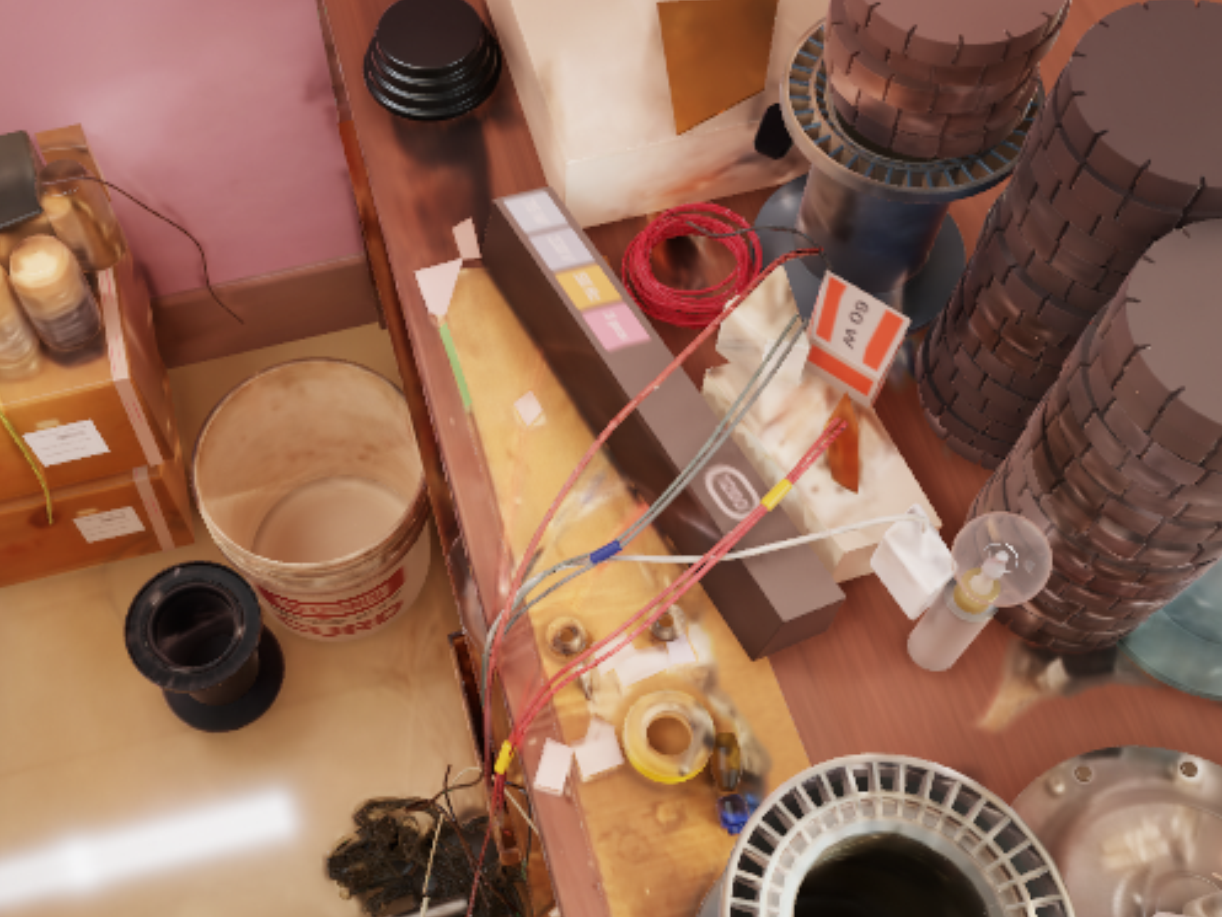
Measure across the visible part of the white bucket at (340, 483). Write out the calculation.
Real span ≈ 36.4 cm
Edges: (279, 364), (346, 641)
Apparent span = sqrt((346 - 279)^2 + (641 - 364)^2) = 285 px
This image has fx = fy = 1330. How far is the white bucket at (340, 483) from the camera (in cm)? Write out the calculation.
Depth = focal length * real span / apparent span = 1330 * 36.4 / 285 = 169.9 cm
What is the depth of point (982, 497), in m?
0.85
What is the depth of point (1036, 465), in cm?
74.0
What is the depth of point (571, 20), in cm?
101.0
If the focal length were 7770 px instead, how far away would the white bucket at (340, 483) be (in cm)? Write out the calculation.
Depth = focal length * real span / apparent span = 7770 * 36.4 / 285 = 992.4 cm
